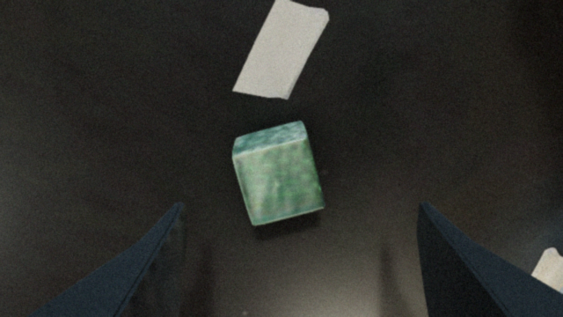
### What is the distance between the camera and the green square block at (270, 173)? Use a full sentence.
The distance from the camera to the green square block at (270, 173) is 20.0 cm.

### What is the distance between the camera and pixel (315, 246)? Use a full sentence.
The distance from the camera to pixel (315, 246) is 24.2 cm.

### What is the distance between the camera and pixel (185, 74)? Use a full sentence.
The distance from the camera to pixel (185, 74) is 21.9 cm.

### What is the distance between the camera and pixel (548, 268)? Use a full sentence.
The distance from the camera to pixel (548, 268) is 24.8 cm.

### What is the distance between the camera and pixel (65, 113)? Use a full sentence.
The distance from the camera to pixel (65, 113) is 22.2 cm.

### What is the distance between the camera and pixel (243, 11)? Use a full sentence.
The distance from the camera to pixel (243, 11) is 21.3 cm.

